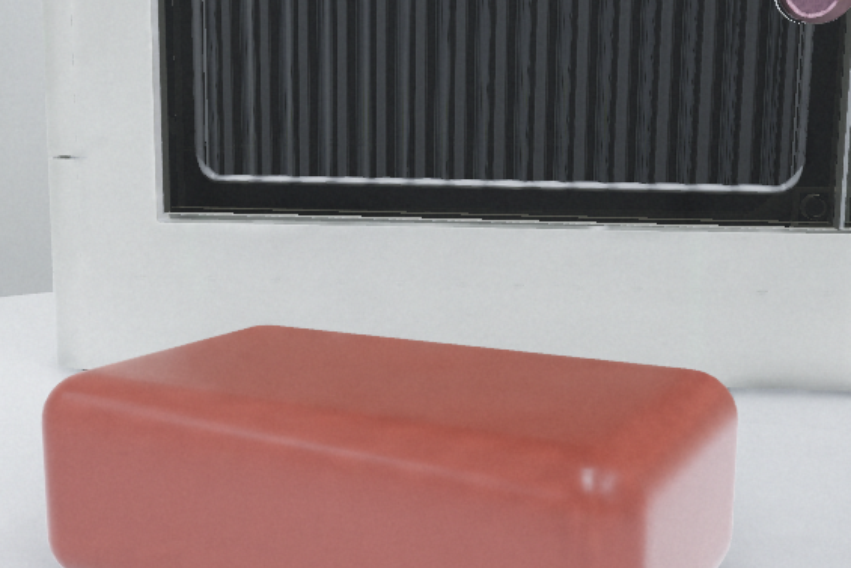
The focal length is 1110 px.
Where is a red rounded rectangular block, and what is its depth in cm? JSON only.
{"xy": [517, 467], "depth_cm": 13.8}
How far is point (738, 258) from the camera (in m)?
0.313
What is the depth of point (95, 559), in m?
0.175
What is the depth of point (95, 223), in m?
0.337
